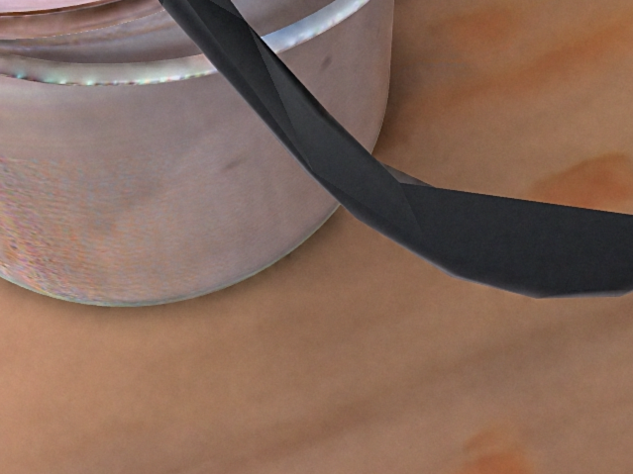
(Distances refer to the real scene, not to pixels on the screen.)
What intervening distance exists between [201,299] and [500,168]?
10.9cm

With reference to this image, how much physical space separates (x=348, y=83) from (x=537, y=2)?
0.410 ft

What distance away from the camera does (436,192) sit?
128 mm

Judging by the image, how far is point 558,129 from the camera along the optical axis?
51.2 cm

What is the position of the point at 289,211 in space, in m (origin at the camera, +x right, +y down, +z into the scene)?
(-0.008, -0.008, 0.470)

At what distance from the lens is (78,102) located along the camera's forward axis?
364mm

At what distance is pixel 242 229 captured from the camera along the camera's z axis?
1.507 ft

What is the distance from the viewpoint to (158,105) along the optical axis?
373 mm

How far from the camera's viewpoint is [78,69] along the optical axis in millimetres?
336

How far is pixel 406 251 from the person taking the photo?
0.497 metres

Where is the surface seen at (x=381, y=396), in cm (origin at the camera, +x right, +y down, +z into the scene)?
(2.0, 5.0, 47.9)

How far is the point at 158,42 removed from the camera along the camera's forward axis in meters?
0.347

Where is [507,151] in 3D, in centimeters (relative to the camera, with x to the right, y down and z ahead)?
(6.4, -2.9, 51.0)

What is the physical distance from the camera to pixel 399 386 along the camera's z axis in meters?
0.480
